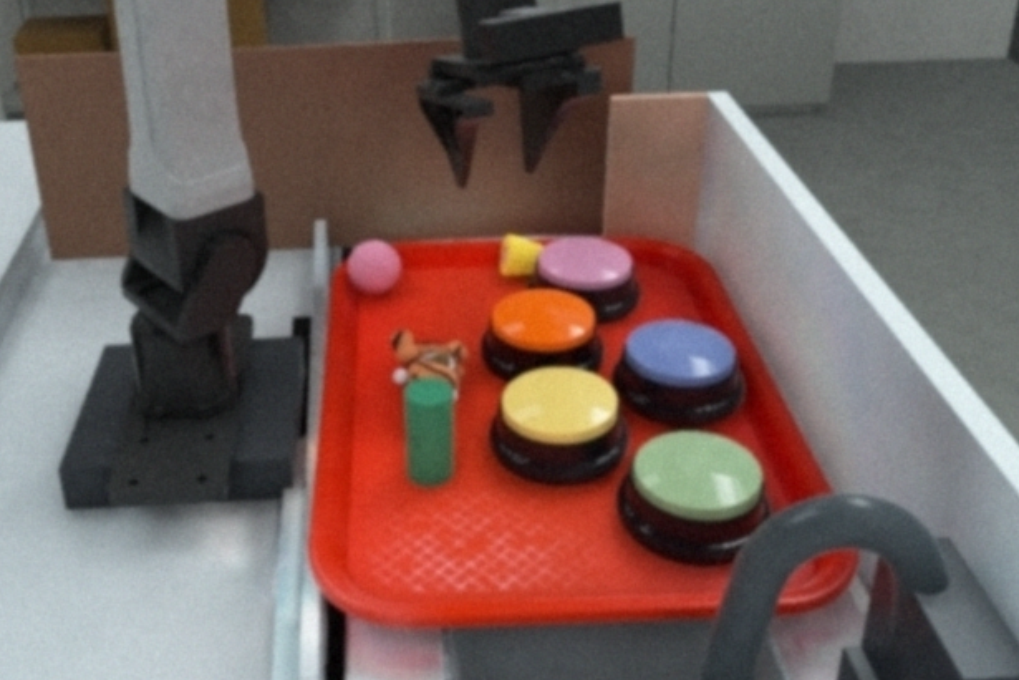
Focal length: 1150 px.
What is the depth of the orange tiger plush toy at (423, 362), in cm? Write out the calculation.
Physical span ≈ 4.7 cm
Edges: (396, 355), (463, 373)
Apparent span = √((463 - 396)² + (373 - 355)²) = 69 px
Depth = focal length · physical span / apparent span = 1150 · 4.7 / 69 = 78.3 cm
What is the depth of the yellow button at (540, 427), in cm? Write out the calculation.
Physical span ≈ 8.6 cm
Edges: (488, 427), (627, 427)
Apparent span = 627 - 488 = 139 px
Depth = focal length · physical span / apparent span = 1150 · 8.6 / 139 = 71.2 cm
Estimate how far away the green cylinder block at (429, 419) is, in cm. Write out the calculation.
Physical span ≈ 6.6 cm
Edges: (429, 376), (429, 487)
Apparent span = 487 - 376 = 111 px
Depth = focal length · physical span / apparent span = 1150 · 6.6 / 111 = 68.4 cm
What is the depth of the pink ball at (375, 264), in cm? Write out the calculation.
Physical span ≈ 4.0 cm
Edges: (355, 285), (392, 248)
Apparent span = √((392 - 355)² + (285 - 248)²) = 52 px
Depth = focal length · physical span / apparent span = 1150 · 4.0 / 52 = 88.5 cm
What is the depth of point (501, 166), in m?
1.002
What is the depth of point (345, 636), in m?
0.626
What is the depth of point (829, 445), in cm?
68.7
